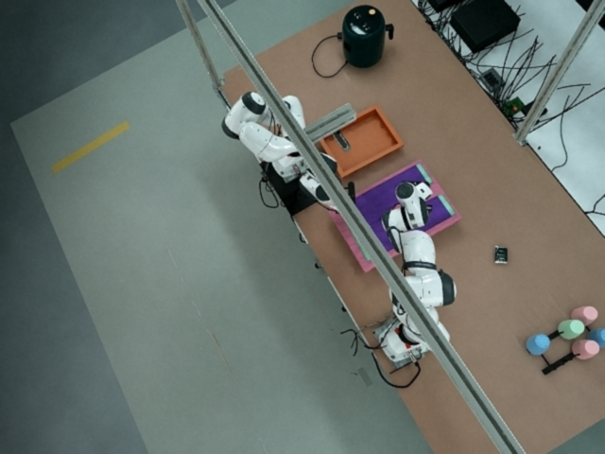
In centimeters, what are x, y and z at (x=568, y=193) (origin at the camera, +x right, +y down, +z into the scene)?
(129.1, -16.3, 249.2)

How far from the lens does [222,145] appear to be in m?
3.613

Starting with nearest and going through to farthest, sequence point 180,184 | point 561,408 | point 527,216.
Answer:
point 561,408, point 527,216, point 180,184

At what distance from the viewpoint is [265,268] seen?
329.5 centimetres

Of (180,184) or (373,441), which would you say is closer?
(373,441)

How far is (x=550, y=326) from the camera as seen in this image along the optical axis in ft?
7.522

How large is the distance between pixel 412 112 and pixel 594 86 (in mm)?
933

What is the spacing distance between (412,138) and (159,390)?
209.4cm

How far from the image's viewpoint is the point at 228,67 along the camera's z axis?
12.518 feet

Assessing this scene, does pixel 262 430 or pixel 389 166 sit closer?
pixel 389 166

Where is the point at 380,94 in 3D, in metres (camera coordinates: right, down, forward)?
(0.419, -0.713, 2.759)

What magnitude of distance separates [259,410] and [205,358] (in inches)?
17.94

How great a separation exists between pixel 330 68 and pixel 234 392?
1962 mm

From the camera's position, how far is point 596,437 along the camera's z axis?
2.794m

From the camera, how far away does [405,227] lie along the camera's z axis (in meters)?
2.008

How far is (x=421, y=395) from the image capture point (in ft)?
7.412

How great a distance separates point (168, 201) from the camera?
3517 mm
